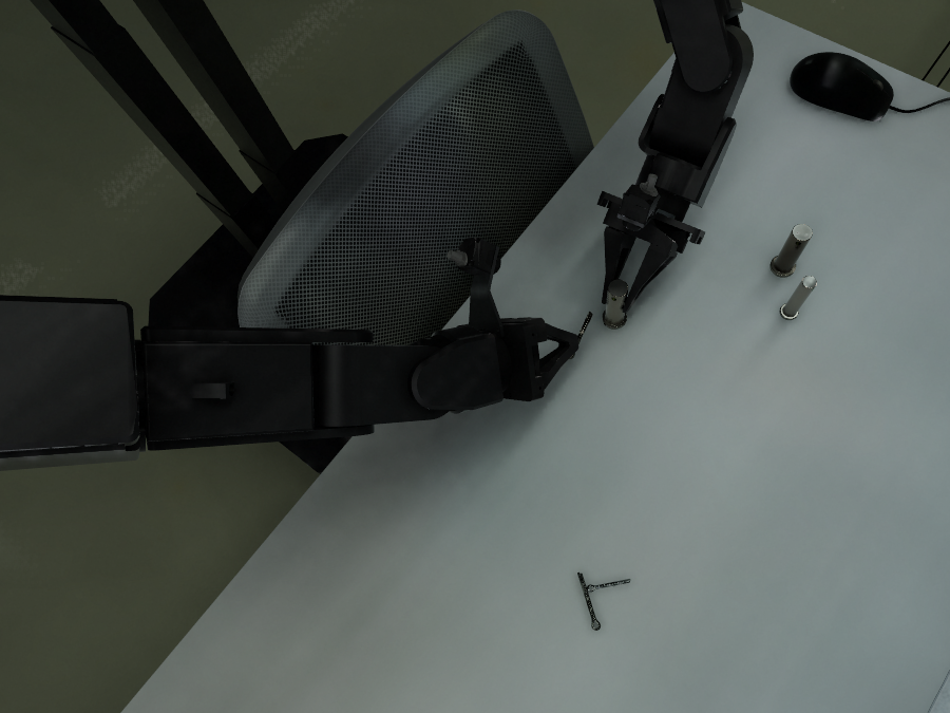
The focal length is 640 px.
object length the black corded computer mouse located at [836, 86] = 0.118 meters.
camera range to the black corded computer mouse located at [836, 86] = 0.728 meters.
